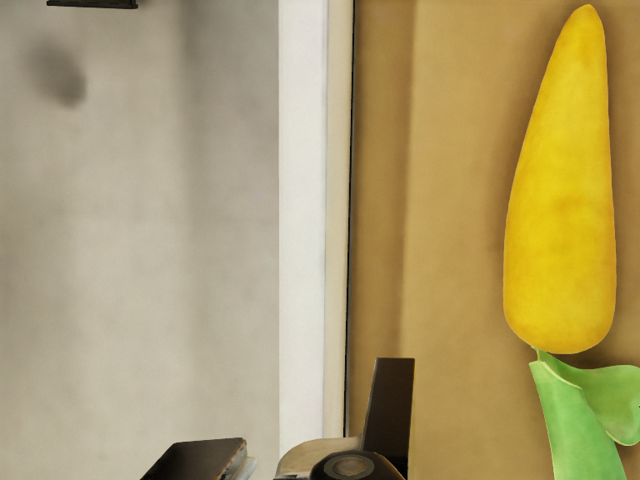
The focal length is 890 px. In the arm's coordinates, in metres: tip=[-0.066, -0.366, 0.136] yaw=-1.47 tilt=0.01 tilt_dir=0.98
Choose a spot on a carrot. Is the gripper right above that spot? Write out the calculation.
Carrot: pixel (559, 292)
Where the gripper would land: (523, 236)
Offset right in the picture ≈ 0.012 m
Offset up in the picture ≈ -0.014 m
Picture right, in the arm's axes = (cos(yaw), sin(yaw)) = (cos(-1.47), sin(-1.47)) = (0.101, -0.995)
Picture up, in the arm's axes = (-sin(yaw), cos(yaw)) = (0.995, 0.101)
Move = offset right × picture right + offset up × picture up = 0.012 × (0.101, -0.995) + (-0.014) × (0.995, 0.101) = (-0.013, -0.013) m
Goal = tip + move = (-0.066, -0.366) + (-0.013, -0.013) = (-0.079, -0.379) m
Length of the move = √((-0.013)² + (-0.013)²) = 0.018 m
Lined up (within 0.02 m)? 0.018 < 0.02, so yes
